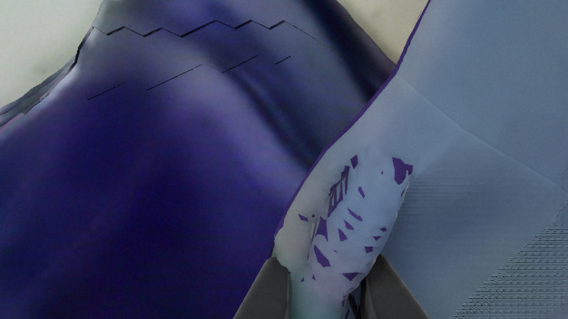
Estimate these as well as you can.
**I wonder if point (69, 159) is further away from the camera than point (544, 58).**
yes

**Which object, point (534, 220) or point (317, 134), has more distance to the camera?**
point (317, 134)

**Could you estimate how much farther point (26, 316) is from the camera than point (329, 112)?**
6.0cm

